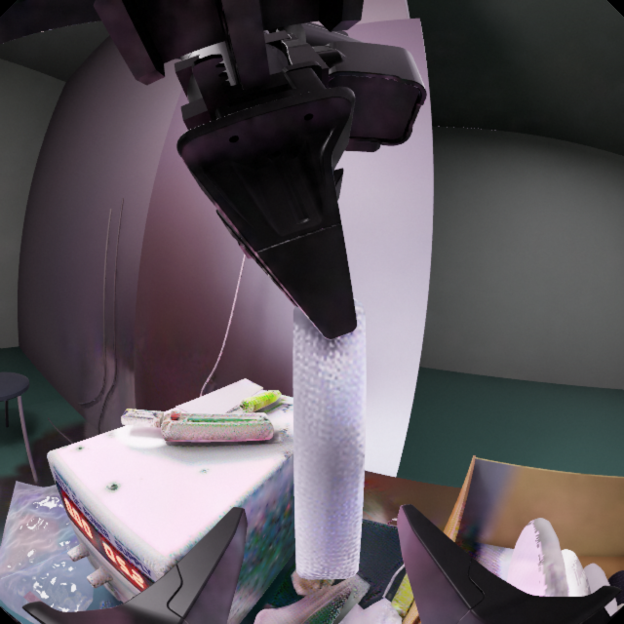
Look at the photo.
how far till the fingertips are even with the spot at (x=569, y=507)
=> Around 57 mm forward.
What translation, sideways and vertical only, points the jaws at the spot at (x=569, y=507)?
=> Adjust 260 mm to the right and 139 mm down.
From the wrist camera view, is the spot at (x=244, y=99) on the gripper's left side?
=> yes
